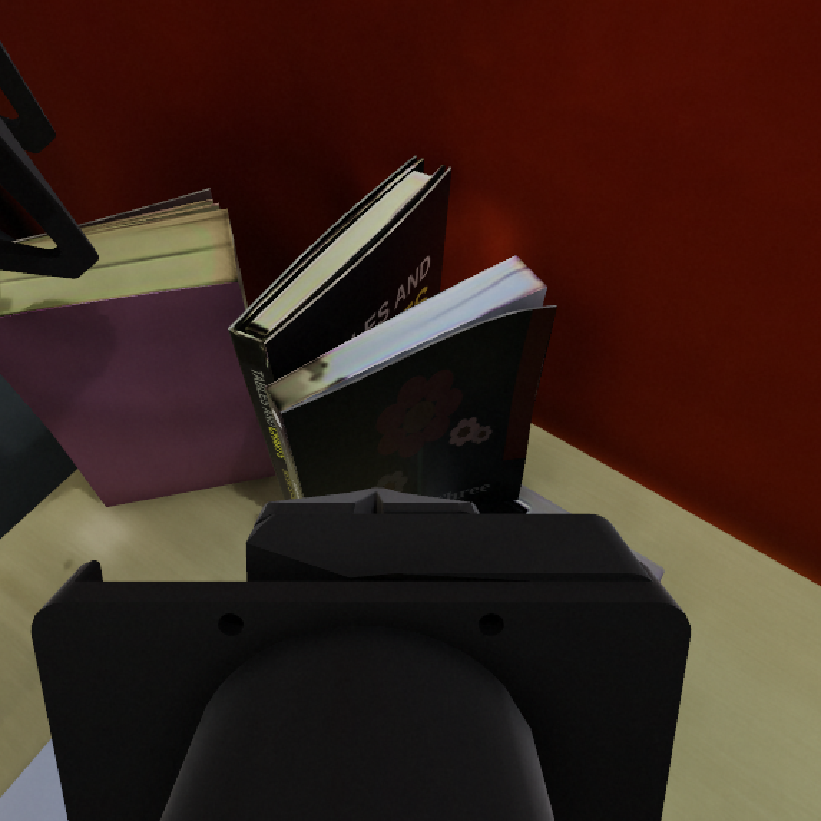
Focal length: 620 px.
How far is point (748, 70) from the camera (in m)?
0.245
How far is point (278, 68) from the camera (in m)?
0.395
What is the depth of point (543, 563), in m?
0.105
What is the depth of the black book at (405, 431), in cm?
32.8
